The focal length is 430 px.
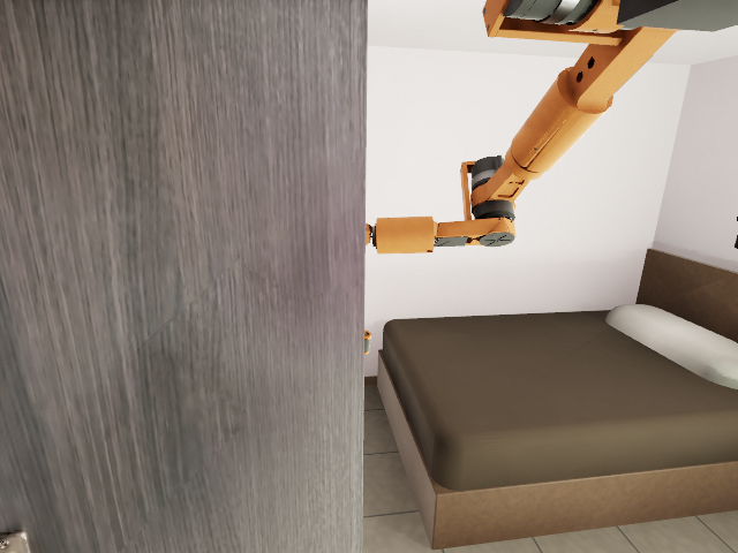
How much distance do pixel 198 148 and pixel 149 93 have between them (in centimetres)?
4.0

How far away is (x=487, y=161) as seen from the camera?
69.4 centimetres

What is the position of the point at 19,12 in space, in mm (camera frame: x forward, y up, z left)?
(230, 143, 189)

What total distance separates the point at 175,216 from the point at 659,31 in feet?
1.412

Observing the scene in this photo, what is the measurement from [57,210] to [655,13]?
0.383 m

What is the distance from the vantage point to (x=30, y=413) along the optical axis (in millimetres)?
289

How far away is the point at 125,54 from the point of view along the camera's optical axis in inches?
9.71

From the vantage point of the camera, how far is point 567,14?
0.336m

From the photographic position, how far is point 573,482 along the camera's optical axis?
175.7cm

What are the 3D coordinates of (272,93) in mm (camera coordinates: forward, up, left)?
(272, 117, 61)

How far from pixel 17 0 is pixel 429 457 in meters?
1.846

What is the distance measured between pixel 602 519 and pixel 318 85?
222.1cm

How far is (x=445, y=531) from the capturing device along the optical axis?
172.3 cm

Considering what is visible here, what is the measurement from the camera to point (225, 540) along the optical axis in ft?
1.170

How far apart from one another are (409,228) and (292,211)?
386 mm

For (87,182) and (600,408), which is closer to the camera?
(87,182)

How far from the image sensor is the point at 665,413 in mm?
1814

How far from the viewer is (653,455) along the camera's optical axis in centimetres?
179.9

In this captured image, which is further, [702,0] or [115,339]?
[115,339]

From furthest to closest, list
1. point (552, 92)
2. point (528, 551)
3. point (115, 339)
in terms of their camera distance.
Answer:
point (528, 551) > point (552, 92) > point (115, 339)

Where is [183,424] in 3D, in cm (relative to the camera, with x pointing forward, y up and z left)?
(31.9, -11.1, 13.9)

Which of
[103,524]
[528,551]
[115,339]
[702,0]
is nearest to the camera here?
[702,0]

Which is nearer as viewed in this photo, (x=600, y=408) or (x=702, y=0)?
(x=702, y=0)
